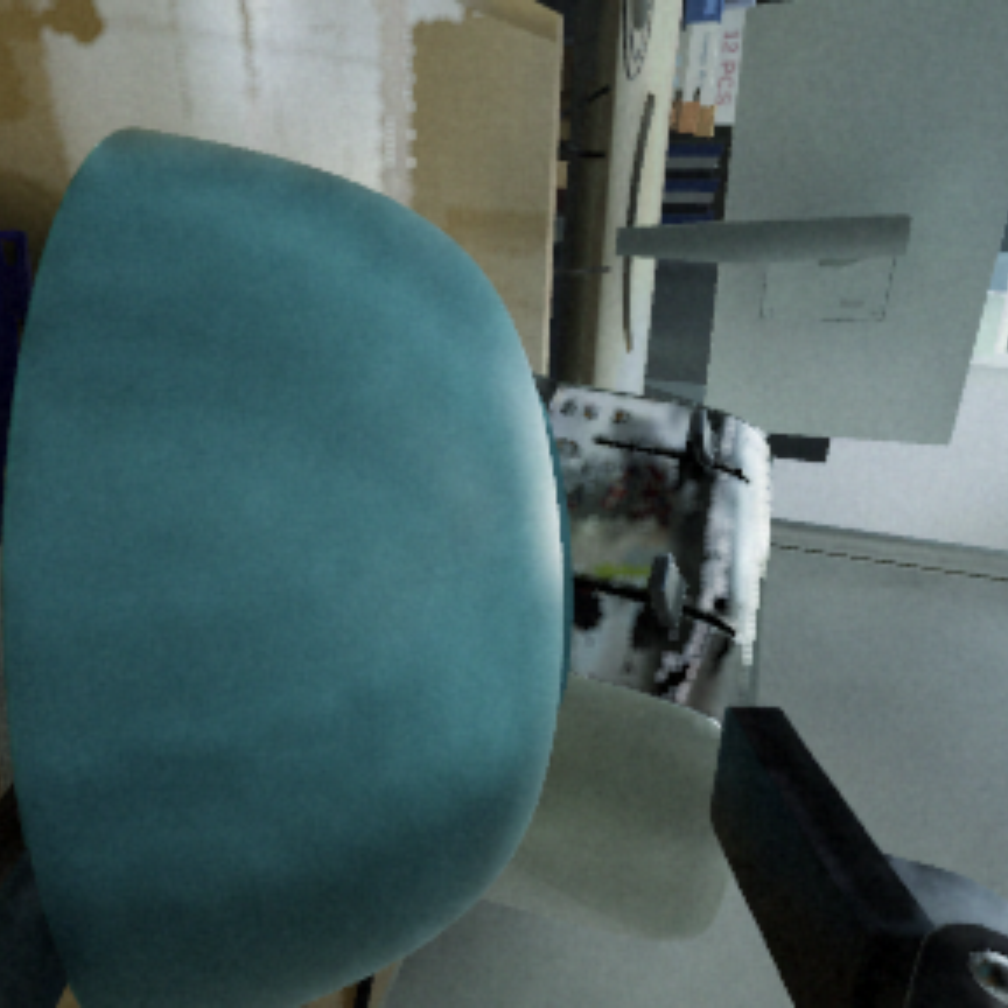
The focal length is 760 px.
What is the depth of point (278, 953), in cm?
10.0
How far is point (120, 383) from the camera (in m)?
0.09
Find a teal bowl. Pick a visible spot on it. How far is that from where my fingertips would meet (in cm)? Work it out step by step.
Where the fingertips would meet: pixel (427, 706), depth ≈ 12.3 cm
Teal bowl: pixel (250, 736), depth ≈ 8.6 cm
Forward = object depth − fingertip depth = 8.6 − 12.3 = -3.7 cm
Right of the fingertips ≈ -2.0 cm
Down from the fingertips ≈ -0.6 cm
Straight-line distance = √(forward² + right² + down²) = √((-3.7)² + (-2.0)² + (-0.6)²) = 4.2 cm
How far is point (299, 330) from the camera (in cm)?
9.5
